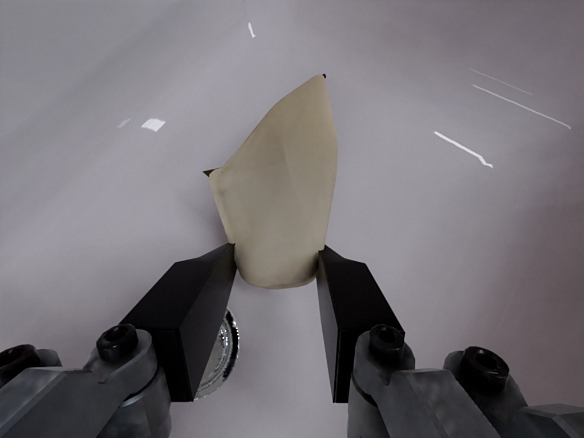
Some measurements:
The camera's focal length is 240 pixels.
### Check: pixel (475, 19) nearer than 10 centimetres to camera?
No.

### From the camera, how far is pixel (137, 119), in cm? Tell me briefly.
The camera is separated from pixel (137, 119) by 18.2 centimetres.

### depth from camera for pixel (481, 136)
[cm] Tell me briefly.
Pixel (481, 136) is at a depth of 18.3 centimetres.

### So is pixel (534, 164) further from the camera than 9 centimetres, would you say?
Yes.

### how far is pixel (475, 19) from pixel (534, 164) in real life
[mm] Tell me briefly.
Taking depth into account, pixel (534, 164) and pixel (475, 19) are 107 millimetres apart.

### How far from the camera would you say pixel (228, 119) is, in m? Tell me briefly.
Relative to the camera, pixel (228, 119) sits at a depth of 0.201 metres.

